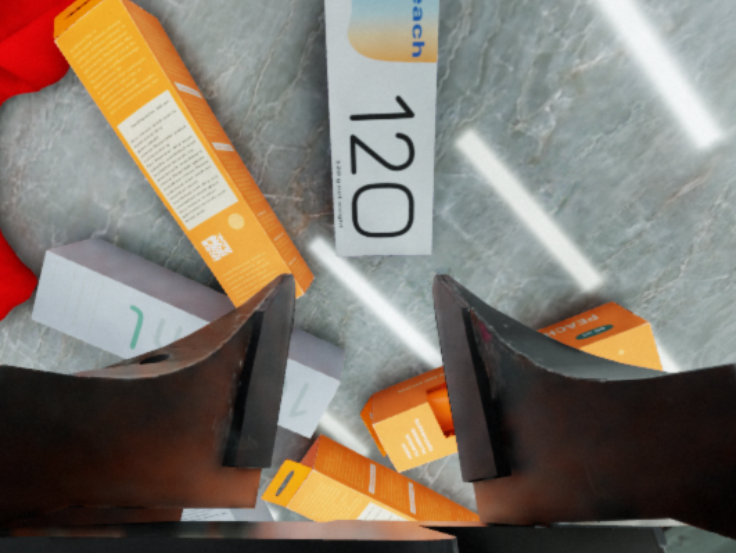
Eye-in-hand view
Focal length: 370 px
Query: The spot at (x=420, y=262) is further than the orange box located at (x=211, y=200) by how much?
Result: 4.1 centimeters
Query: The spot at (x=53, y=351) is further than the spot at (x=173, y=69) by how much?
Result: 6.9 centimeters
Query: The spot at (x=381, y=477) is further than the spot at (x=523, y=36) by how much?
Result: 6.7 centimeters
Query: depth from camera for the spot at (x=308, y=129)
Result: 20.1 centimeters
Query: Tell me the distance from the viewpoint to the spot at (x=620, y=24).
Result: 18.5 centimeters
